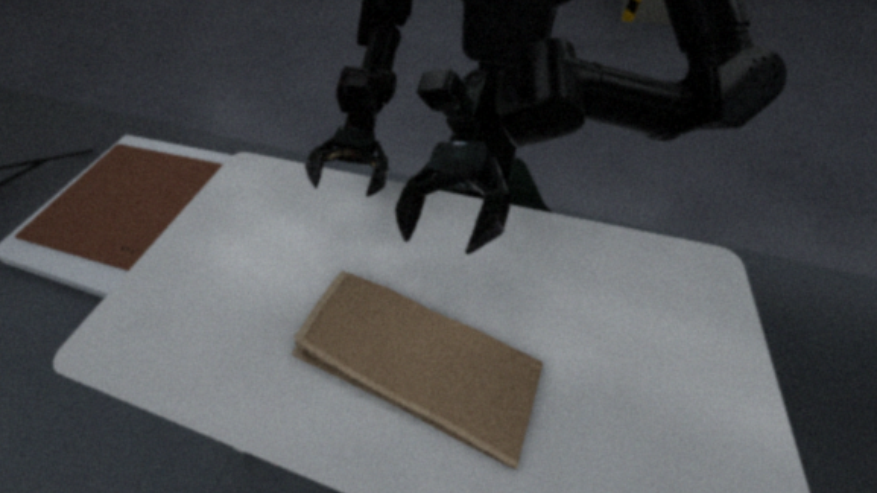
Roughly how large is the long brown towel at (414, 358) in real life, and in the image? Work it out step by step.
Physical span ≈ 39.0 cm
Edges: (313, 308), (530, 416)
Span in the image = √((530 - 313)² + (416 - 308)²) = 242 px
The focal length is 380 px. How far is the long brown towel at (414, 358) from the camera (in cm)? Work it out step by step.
Distance = focal length × physical span / span in the image = 380 × 39.0 / 242 = 61.2 cm
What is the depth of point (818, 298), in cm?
149.5
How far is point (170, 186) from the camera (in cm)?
193.1
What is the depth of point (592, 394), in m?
0.604
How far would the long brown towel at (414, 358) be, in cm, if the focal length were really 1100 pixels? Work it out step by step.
Distance = focal length × physical span / span in the image = 1100 × 39.0 / 242 = 177.3 cm
